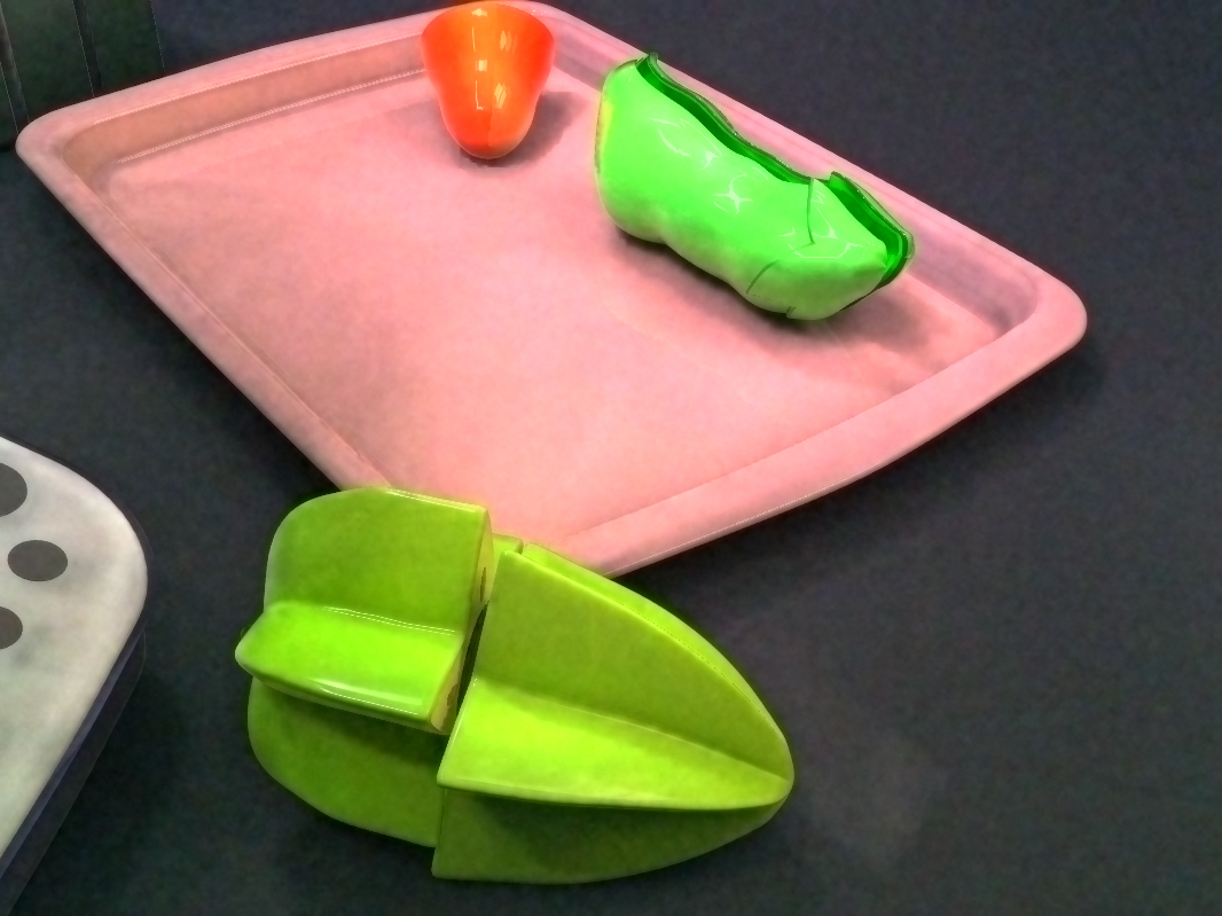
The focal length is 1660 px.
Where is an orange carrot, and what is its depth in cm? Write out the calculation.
Position in the image: (491, 79)
Endpoints: (471, 3), (520, 140)
Span in pixels = sqrt((520 - 471)^2 + (140 - 3)^2) = 145 px
Real span ≈ 3.7 cm
Depth = focal length * real span / span in pixels = 1660 * 3.7 / 145 = 42.4 cm
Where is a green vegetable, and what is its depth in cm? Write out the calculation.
Position in the image: (704, 222)
Endpoints: (688, 261), (754, 161)
Span in pixels = sqrt((754 - 688)^2 + (261 - 161)^2) = 120 px
Real span ≈ 2.5 cm
Depth = focal length * real span / span in pixels = 1660 * 2.5 / 120 = 34.6 cm
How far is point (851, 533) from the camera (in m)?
0.296
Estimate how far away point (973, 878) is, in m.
0.235
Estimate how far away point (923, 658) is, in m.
0.271
